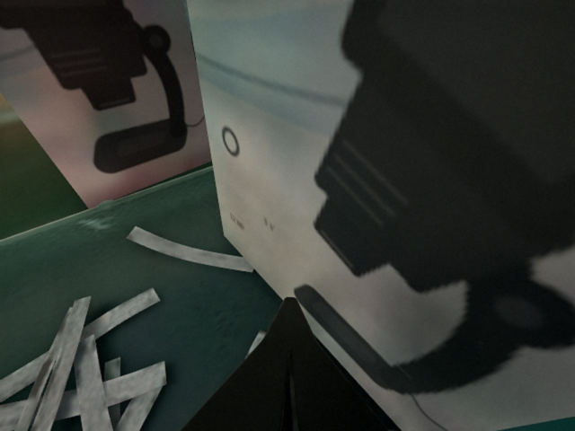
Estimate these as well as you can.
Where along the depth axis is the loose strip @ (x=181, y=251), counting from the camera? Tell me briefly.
Looks like 171mm.
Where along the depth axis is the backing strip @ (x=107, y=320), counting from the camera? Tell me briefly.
Looks like 140mm.
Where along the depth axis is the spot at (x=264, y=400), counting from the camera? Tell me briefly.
Looks like 50mm.
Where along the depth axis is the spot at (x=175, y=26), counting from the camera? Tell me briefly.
Looks like 167mm.
